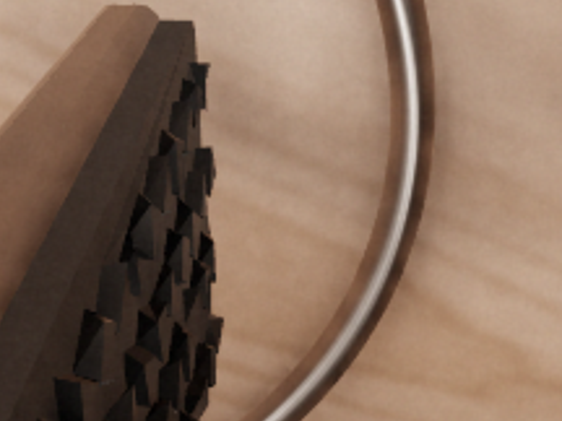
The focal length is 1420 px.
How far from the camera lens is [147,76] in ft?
0.258

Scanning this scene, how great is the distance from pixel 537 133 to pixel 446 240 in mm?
12

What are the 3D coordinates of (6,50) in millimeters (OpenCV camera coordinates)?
(-22, -13, 115)

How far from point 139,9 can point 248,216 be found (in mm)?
35

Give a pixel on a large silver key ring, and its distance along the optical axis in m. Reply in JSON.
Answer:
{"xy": [412, 146], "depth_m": 0.111}

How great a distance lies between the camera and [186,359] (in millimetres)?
81

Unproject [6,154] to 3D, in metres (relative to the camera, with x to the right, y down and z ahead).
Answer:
(-0.013, -0.003, 0.067)

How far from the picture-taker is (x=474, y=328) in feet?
0.403

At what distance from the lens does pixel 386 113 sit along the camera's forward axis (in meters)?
0.115

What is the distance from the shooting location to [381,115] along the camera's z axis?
115mm

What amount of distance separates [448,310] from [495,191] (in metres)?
0.012

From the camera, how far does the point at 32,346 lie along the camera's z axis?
0.171 feet

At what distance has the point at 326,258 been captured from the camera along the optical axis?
0.121m

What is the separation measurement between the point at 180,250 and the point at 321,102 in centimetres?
4.0

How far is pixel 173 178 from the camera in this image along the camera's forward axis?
7.6 centimetres
